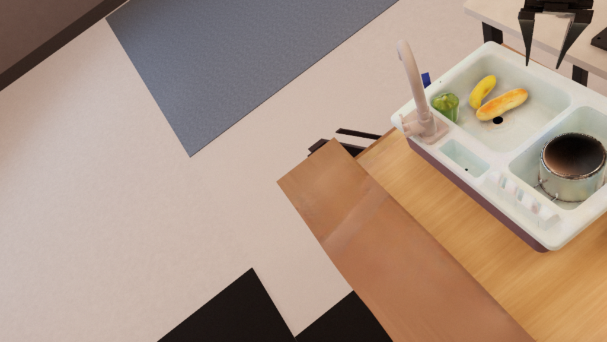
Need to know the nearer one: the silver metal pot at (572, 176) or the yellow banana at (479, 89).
Measured from the camera, the closer of the silver metal pot at (572, 176) and the yellow banana at (479, 89) is the silver metal pot.
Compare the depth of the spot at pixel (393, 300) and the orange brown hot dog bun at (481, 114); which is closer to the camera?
In the comparison between the spot at pixel (393, 300) and the orange brown hot dog bun at (481, 114), the closer to the camera is the spot at pixel (393, 300).
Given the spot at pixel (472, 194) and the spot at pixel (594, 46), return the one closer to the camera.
Depth-wise, of the spot at pixel (472, 194) and the spot at pixel (594, 46), the nearer is the spot at pixel (472, 194).
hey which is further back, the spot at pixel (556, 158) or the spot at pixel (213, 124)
Of the spot at pixel (556, 158) and the spot at pixel (213, 124), the camera is farther from the spot at pixel (213, 124).
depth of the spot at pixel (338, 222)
The distance between the lens and the spot at pixel (338, 222) is 82.4 cm.
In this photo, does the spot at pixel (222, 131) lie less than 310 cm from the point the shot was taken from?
Yes.
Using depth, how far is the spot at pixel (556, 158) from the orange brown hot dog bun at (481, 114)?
A straight line from the spot at pixel (556, 158) to the orange brown hot dog bun at (481, 114) would be 19.3 cm long.
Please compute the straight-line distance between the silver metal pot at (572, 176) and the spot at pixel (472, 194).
Measured in 3D, the distance from the silver metal pot at (572, 176) to the spot at pixel (472, 194) is 16.0 cm.
